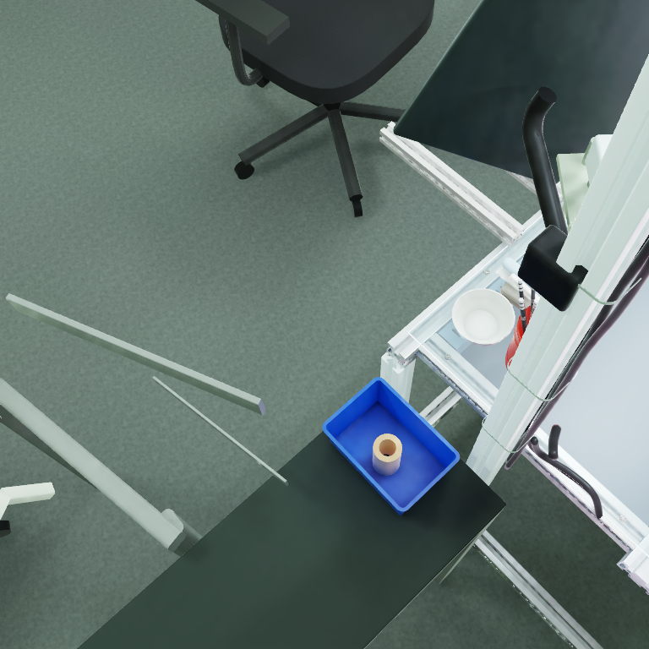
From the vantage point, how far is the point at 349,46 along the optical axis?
1790 mm

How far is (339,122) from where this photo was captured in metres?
2.144

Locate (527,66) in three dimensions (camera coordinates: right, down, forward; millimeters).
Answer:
(155, -197, 561)

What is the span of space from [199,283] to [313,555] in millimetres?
1187

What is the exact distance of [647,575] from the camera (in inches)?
38.44

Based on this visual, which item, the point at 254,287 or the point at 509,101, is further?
the point at 254,287

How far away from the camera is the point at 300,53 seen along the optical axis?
178.8 centimetres

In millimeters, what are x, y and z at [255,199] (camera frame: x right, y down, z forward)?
(-205, -371, 2192)

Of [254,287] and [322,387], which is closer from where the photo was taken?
[322,387]

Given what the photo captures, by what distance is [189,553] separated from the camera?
3.403 ft

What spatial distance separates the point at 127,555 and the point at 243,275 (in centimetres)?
80.0

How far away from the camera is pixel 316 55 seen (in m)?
1.784

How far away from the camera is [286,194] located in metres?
2.194

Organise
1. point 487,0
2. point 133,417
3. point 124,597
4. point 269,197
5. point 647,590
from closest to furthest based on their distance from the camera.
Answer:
point 487,0 → point 647,590 → point 124,597 → point 133,417 → point 269,197

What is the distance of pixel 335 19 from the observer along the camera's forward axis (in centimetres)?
183.2

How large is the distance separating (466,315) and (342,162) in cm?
107.6

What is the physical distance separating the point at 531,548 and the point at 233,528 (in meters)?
0.944
